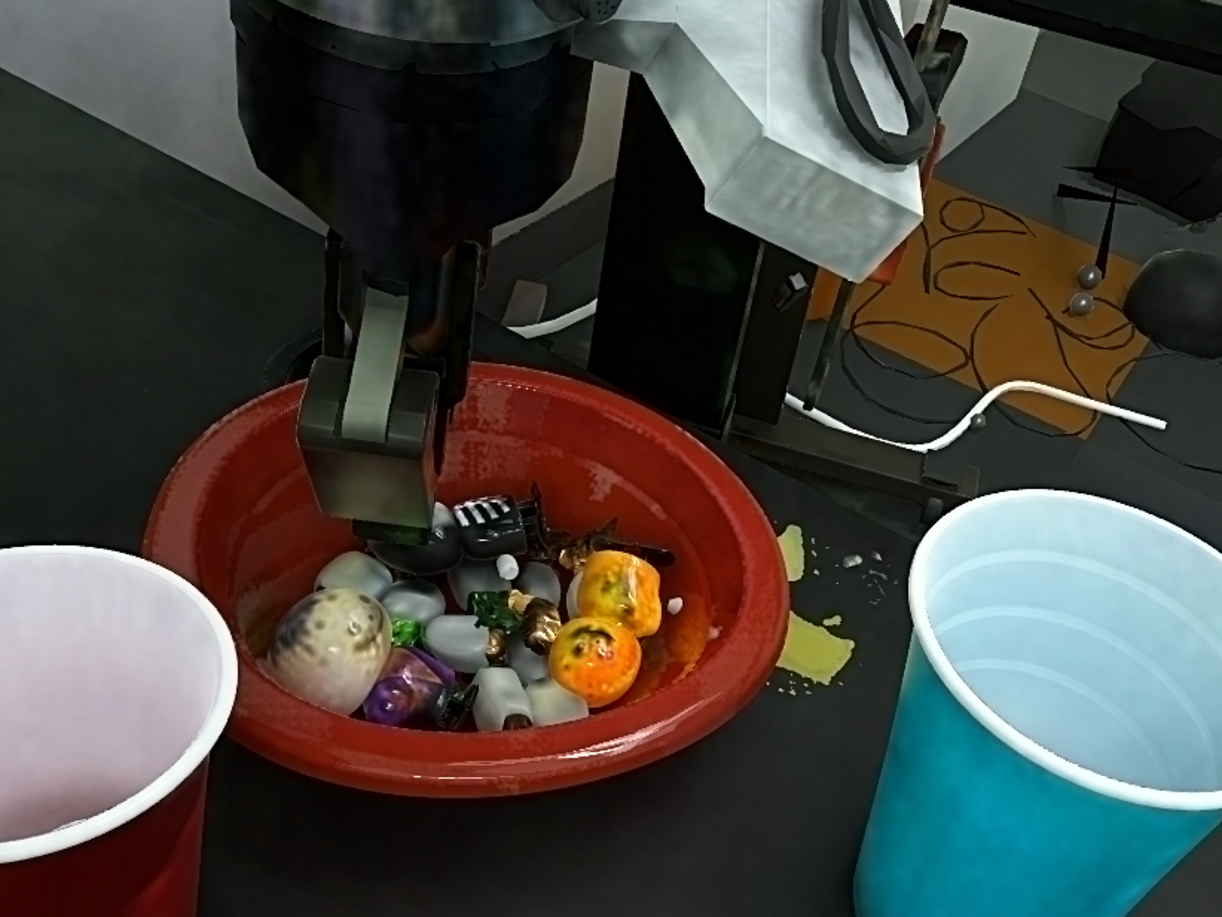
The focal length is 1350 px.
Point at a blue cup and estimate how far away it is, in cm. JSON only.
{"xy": [1121, 624], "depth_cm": 35.3}
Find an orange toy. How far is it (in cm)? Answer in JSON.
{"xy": [596, 669], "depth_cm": 39.1}
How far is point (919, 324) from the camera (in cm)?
209.6
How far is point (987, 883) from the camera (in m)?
0.311
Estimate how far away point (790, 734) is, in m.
0.417
